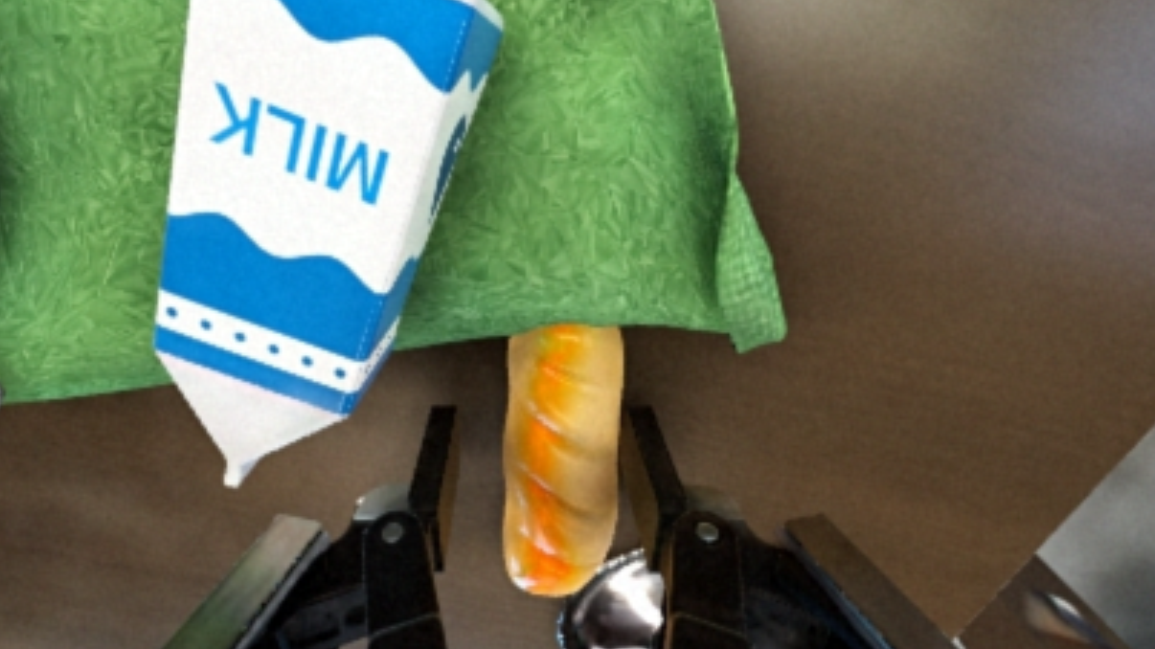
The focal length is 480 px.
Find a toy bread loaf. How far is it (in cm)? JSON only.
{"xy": [581, 437], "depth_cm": 11.5}
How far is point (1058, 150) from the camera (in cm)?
10.7
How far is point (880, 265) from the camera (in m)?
0.119
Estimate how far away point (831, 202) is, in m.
0.114
